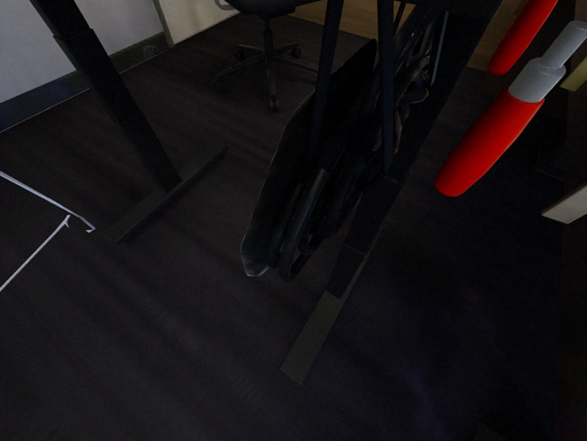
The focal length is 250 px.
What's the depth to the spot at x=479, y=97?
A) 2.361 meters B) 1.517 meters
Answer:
B
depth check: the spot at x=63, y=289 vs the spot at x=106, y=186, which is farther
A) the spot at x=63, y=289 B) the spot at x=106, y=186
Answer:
B
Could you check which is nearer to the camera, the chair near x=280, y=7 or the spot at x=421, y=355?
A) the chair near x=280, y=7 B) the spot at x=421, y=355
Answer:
B
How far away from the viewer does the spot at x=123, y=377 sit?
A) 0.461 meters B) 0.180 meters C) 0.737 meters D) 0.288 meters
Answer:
C
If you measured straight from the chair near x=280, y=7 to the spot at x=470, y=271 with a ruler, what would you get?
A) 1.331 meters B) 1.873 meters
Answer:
A
